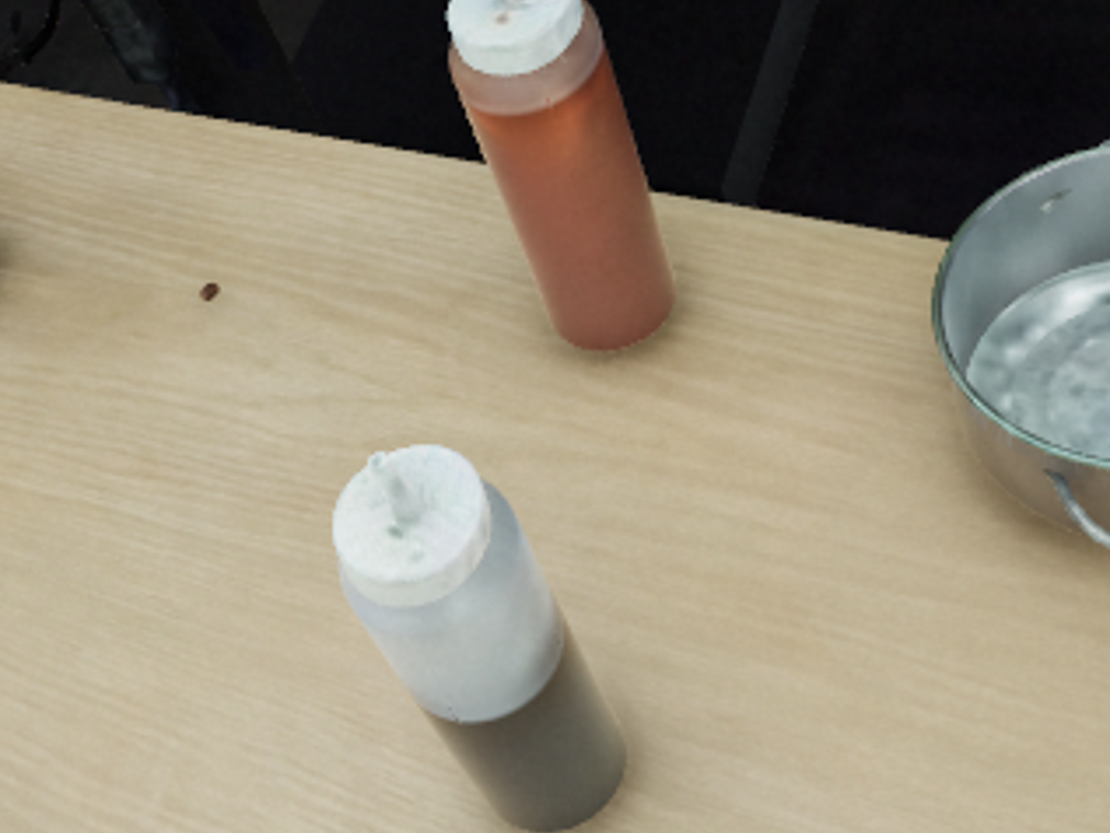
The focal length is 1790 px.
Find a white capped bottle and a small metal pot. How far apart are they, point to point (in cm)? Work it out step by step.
White capped bottle: pixel (555, 187), depth ≈ 57.3 cm
Small metal pot: pixel (1073, 232), depth ≈ 58.3 cm
Gap in the image plane ≈ 17.0 cm
Depth gap = 58.3 − 57.3 = 1.0 cm
Total distance = √(gap in the image plane² + depth gap²) = √(17.0² + 1.0²) = 17.0 cm
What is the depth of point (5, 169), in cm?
81.6
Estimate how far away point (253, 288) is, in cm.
72.0
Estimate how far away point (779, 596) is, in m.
0.565
